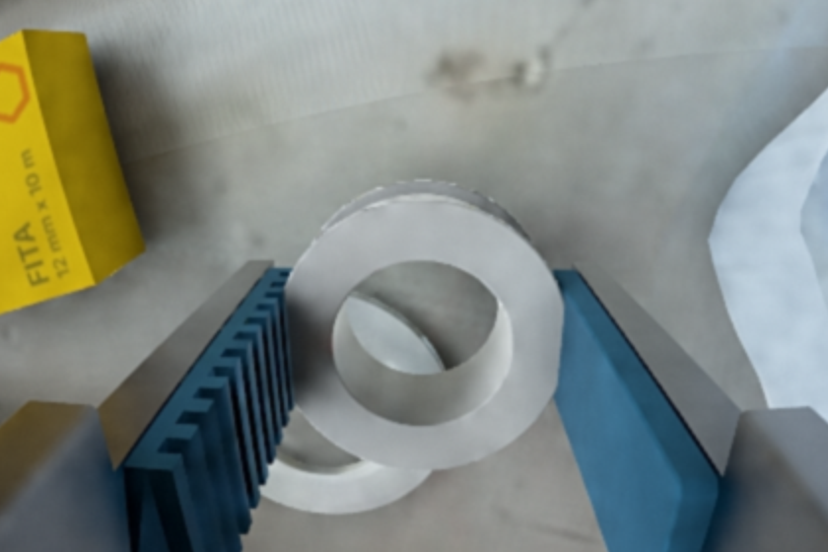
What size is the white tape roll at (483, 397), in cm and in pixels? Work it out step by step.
True span: about 3.9 cm
Edge pixels: (414, 181), (438, 468)
Span in pixels = sqrt((438 - 414)^2 + (468 - 181)^2) = 288 px
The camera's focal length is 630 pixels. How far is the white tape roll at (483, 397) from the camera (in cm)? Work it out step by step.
Depth = focal length * true span / span in pixels = 630 * 3.9 / 288 = 8.5 cm
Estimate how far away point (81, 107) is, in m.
0.09
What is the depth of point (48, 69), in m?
0.08
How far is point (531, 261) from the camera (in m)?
0.07
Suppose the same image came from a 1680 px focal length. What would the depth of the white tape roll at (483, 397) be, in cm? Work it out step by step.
Depth = focal length * true span / span in pixels = 1680 * 3.9 / 288 = 22.8 cm
